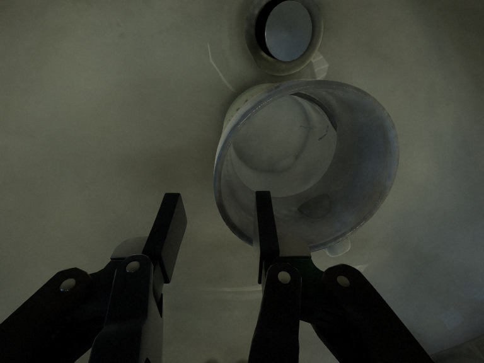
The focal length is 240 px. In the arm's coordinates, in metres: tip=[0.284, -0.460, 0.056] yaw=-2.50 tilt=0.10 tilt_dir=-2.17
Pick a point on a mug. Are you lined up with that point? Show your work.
Mug: at (320, 197)
Where the gripper would land: (219, 189)
Gap right in the picture ≈ 0.066 m
Gap up in the picture ≈ -0.017 m
Picture right, in the arm's axes = (cos(yaw), sin(yaw)) = (cos(-2.50), sin(-2.50)) = (-0.801, -0.598)
Picture up, in the arm's axes = (-sin(yaw), cos(yaw)) = (0.598, -0.801)
Move = gap right × picture right + gap up × picture up = 0.066 × (-0.801, -0.598) + (-0.017) × (0.598, -0.801) = (-0.063, -0.026) m
Target = tip + move = (0.284, -0.460) + (-0.063, -0.026) = (0.221, -0.486) m
Length of the move = √((-0.063)² + (-0.026)²) = 0.068 m
Lined up (within 0.02 m)? 0.068 ≥ 0.02, so no
